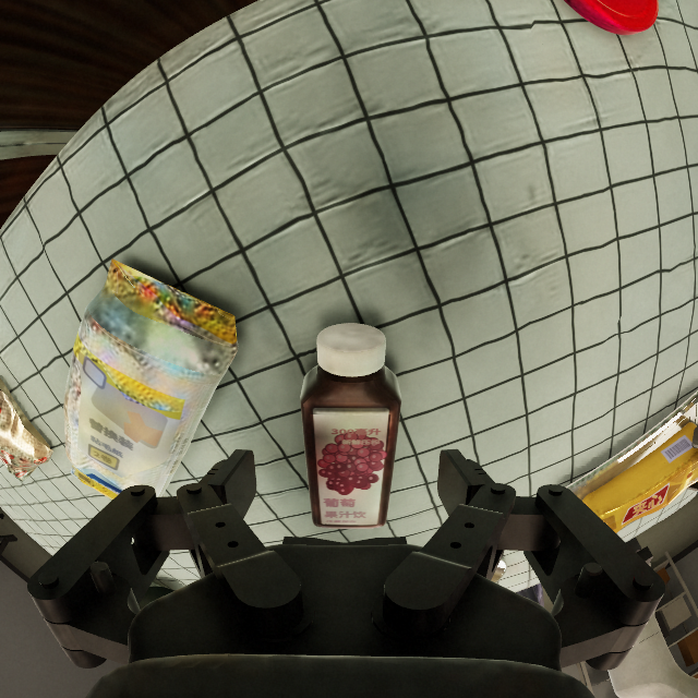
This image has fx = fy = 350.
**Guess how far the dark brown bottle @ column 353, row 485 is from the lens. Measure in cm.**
21.9 centimeters.

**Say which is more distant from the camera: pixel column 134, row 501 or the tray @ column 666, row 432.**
The tray @ column 666, row 432.

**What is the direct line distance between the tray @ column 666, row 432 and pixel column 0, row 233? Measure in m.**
0.635 meters.

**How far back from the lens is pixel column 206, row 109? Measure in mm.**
147 millimeters.

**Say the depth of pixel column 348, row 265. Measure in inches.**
7.5 inches.

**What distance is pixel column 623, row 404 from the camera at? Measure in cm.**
23.9 centimeters.

